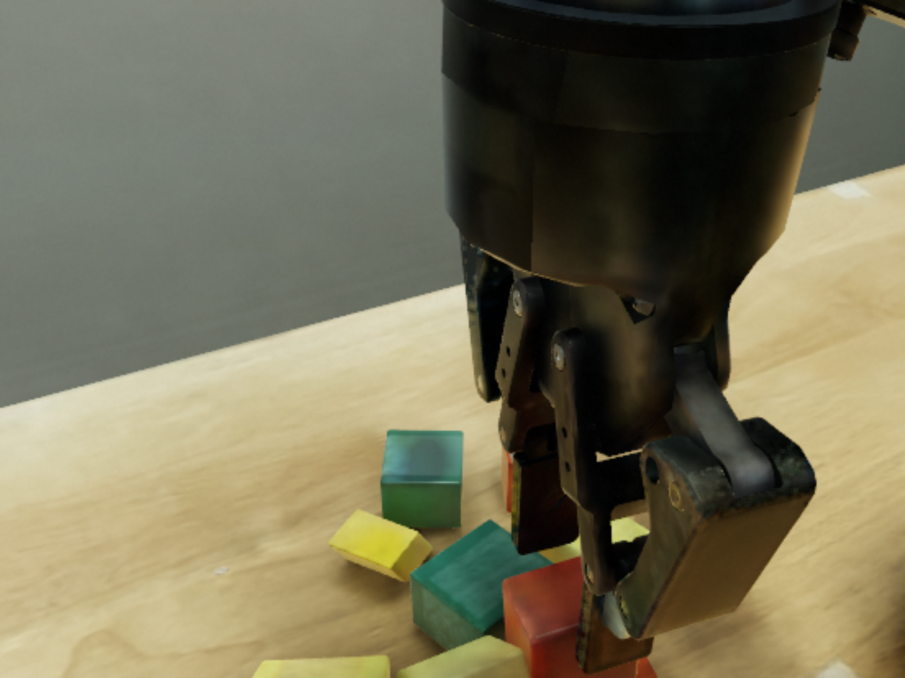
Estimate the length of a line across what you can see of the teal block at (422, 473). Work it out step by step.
Physical span ≈ 4.0 cm
Edges: (422, 431), (422, 526)
Span in the image = 526 - 431 = 95 px
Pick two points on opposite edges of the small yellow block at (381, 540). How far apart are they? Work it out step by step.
Physical span ≈ 1.9 cm
Edges: (371, 568), (389, 520)
Span in the image = √((389 - 371)² + (568 - 520)²) = 51 px
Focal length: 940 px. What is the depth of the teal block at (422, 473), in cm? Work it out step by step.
Distance = focal length · physical span / span in the image = 940 · 4.0 / 95 = 39.6 cm
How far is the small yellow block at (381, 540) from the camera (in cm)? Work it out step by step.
Distance = focal length · physical span / span in the image = 940 · 1.9 / 51 = 35.0 cm
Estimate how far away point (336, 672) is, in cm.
28.6
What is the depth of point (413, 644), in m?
0.339
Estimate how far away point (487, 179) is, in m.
0.179
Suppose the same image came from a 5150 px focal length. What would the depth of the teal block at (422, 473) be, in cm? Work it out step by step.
Distance = focal length · physical span / span in the image = 5150 · 4.0 / 95 = 216.8 cm
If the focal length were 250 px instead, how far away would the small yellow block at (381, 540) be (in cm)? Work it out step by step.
Distance = focal length · physical span / span in the image = 250 · 1.9 / 51 = 9.3 cm
